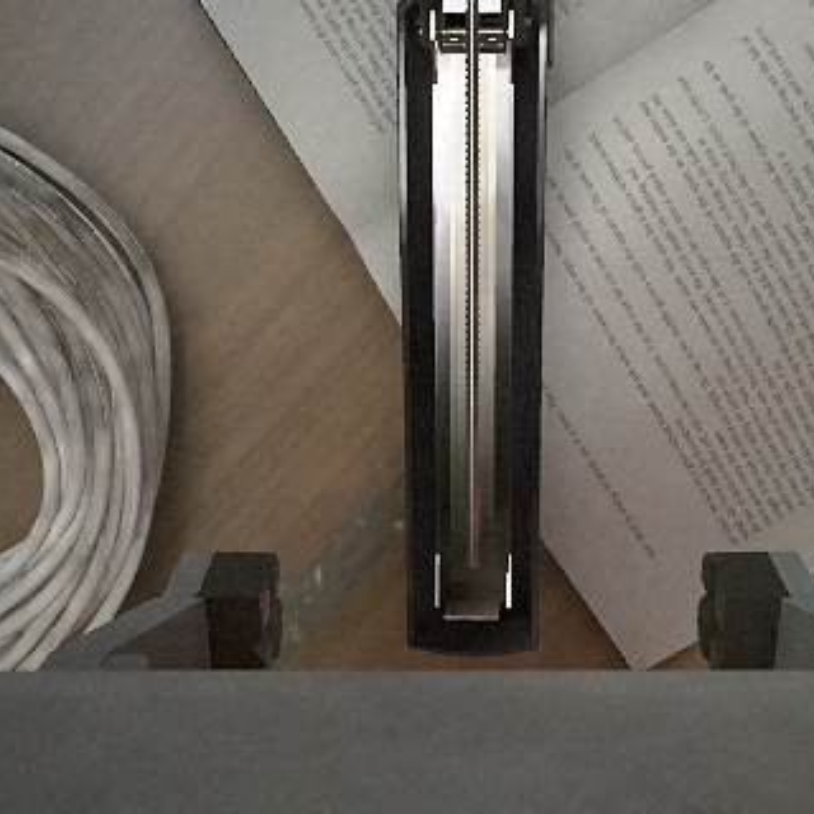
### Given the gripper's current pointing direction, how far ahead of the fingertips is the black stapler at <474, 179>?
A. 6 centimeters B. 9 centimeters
B

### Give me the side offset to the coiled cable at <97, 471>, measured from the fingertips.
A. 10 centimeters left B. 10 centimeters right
A

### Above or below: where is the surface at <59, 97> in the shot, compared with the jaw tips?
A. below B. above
B

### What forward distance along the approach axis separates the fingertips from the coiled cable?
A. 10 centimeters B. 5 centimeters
A

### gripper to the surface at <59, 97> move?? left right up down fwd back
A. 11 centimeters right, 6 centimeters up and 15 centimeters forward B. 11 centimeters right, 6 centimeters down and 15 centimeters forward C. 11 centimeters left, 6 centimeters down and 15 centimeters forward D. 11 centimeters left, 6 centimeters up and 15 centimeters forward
D

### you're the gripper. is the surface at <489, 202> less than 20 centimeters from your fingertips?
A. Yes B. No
A

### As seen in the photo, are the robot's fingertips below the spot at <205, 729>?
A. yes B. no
B

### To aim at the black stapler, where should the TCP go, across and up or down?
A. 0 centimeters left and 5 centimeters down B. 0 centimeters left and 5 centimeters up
B

